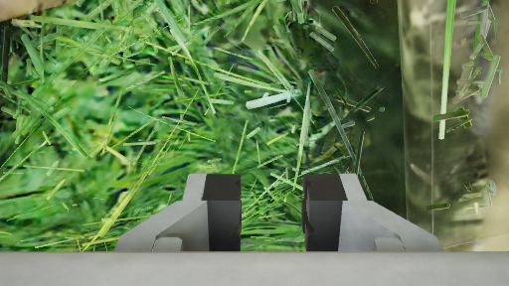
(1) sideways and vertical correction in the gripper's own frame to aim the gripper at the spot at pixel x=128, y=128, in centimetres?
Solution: 11.5 cm left, 8.9 cm down
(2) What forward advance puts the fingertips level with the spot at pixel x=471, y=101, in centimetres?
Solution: Approx. 26.5 cm
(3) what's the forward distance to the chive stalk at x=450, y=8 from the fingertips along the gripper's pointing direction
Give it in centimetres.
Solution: Approx. 25.8 cm
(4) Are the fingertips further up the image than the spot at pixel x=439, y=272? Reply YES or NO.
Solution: YES
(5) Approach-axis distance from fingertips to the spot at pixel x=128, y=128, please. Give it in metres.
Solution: Approx. 0.258 m
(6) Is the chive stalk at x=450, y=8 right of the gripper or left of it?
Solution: Right
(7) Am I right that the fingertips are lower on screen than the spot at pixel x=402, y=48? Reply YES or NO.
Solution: YES
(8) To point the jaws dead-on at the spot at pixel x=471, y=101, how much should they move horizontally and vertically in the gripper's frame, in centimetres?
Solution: 18.3 cm right, 6.7 cm down
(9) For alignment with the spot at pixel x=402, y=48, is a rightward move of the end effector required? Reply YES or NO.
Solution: YES
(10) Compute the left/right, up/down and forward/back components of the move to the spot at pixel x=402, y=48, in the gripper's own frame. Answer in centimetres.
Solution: 11.9 cm right, 2.2 cm down, 27.2 cm forward
